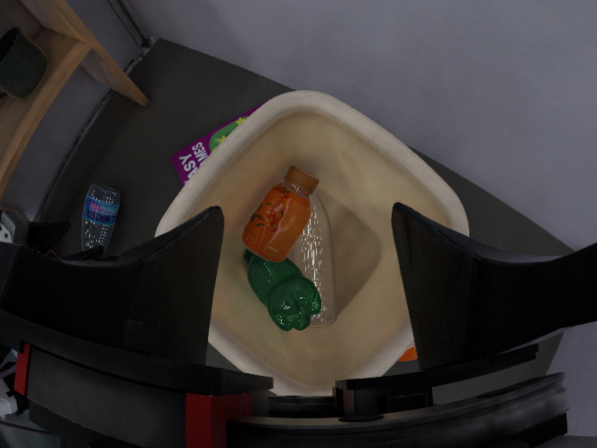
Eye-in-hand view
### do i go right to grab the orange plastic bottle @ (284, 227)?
no

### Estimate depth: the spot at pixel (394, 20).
about 284 mm

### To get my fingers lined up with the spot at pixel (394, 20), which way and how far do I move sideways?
right: 97 mm

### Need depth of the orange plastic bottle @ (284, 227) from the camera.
about 349 mm

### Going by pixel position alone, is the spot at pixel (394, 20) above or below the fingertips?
above

